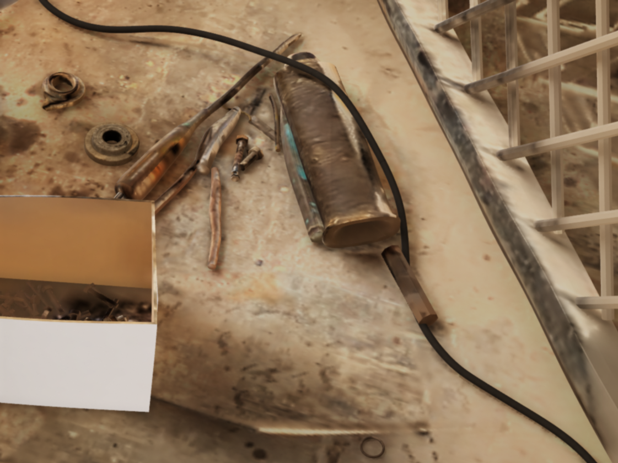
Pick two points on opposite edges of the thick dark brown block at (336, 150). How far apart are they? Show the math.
Actual size ≈ 7.5 cm
Edge pixels: (301, 162), (367, 141)
Size in the image = √((367 - 301)² + (162 - 141)²) = 69 px
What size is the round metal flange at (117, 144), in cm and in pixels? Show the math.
Actual size ≈ 5.8 cm
Edge pixels: (84, 144), (139, 144)
Size in the image = 139 - 84 = 55 px
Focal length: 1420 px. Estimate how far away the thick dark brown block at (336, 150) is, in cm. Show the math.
Distance = focal length · actual size / size in the image = 1420 · 7.5 / 69 = 154.3 cm
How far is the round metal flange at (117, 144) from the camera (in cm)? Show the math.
Distance = focal length · actual size / size in the image = 1420 · 5.8 / 55 = 149.7 cm
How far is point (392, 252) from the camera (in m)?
1.454
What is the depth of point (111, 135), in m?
1.518
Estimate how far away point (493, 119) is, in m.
1.484
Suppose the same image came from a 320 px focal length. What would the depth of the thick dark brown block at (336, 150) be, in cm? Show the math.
Distance = focal length · actual size / size in the image = 320 · 7.5 / 69 = 34.8 cm
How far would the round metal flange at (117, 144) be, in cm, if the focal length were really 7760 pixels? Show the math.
Distance = focal length · actual size / size in the image = 7760 · 5.8 / 55 = 818.3 cm
